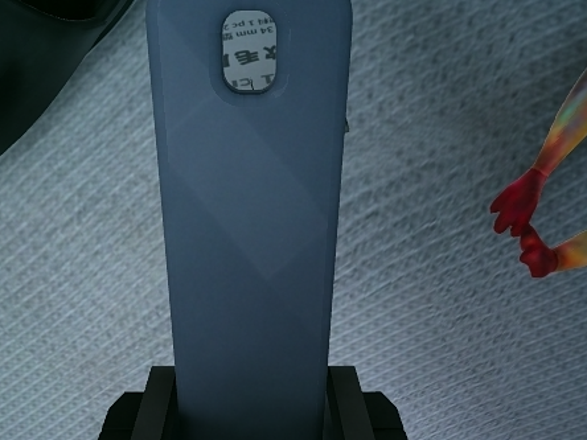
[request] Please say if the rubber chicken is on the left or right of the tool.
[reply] Right
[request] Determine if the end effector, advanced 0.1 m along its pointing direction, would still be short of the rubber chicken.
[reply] Yes
